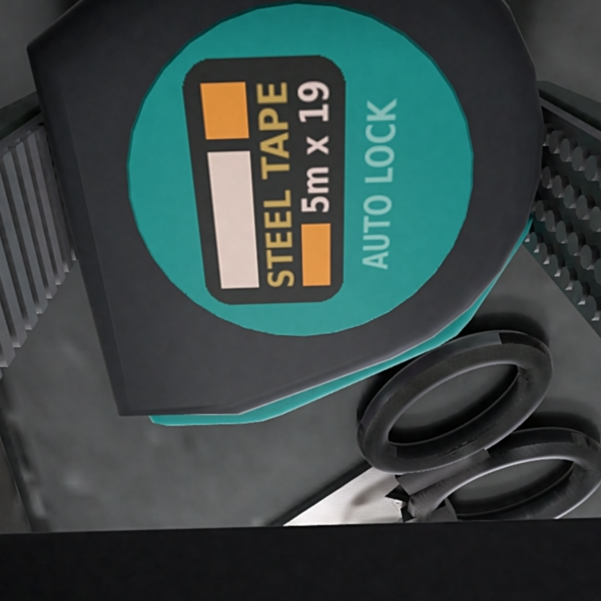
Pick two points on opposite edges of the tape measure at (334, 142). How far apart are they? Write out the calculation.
Physical size ≈ 6.8 cm
Edge pixels: (65, 210), (539, 92)
Apparent size = √((539 − 65)² + (210 − 92)²) = 488 px
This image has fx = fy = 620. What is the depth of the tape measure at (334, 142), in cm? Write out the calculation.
Distance = focal length × physical size / apparent size = 620 × 6.8 / 488 = 8.6 cm
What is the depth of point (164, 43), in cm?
7.8
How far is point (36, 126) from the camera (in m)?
0.09
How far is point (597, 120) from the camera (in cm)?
8.2
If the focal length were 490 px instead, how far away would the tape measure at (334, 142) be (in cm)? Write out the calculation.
Distance = focal length × physical size / apparent size = 490 × 6.8 / 488 = 6.8 cm
